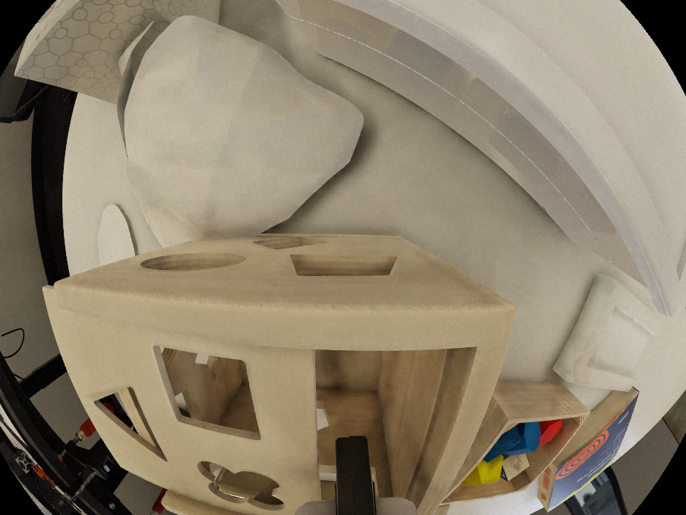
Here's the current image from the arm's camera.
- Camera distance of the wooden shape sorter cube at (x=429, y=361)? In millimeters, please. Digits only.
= 84
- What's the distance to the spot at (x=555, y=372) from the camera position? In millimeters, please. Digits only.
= 211
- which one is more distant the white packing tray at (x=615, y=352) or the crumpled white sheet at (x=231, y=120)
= white packing tray
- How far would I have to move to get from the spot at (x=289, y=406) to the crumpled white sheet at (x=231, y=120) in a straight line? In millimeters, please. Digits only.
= 136
